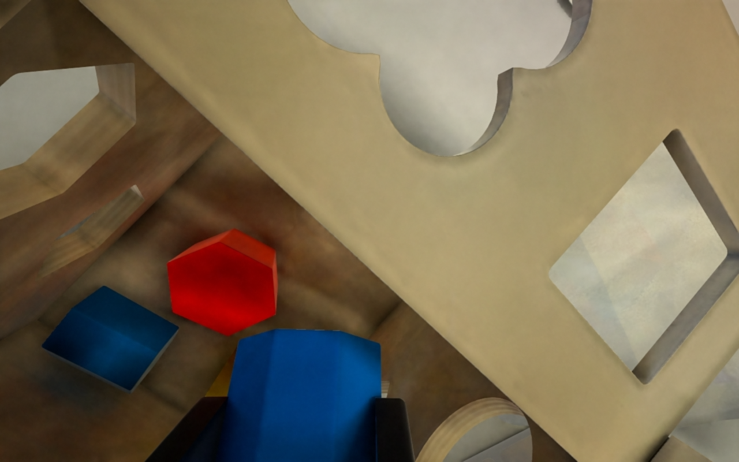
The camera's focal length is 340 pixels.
[request] Which way is the blue block at (x=96, y=335) from the gripper, left or right?
[reply] left
[request] Which direction, left or right, aligns the end effector with the red hexagon block at (x=244, y=294)?
[reply] left
[request] What's the remaining forward stroke to the red hexagon block at (x=244, y=294)? (in centimeters) Just the number.
[reply] 4.2
[request] How far does the blue block at (x=96, y=335) lie from the point of view of this shot? (in centimeters) Just the number.
[reply] 12.7
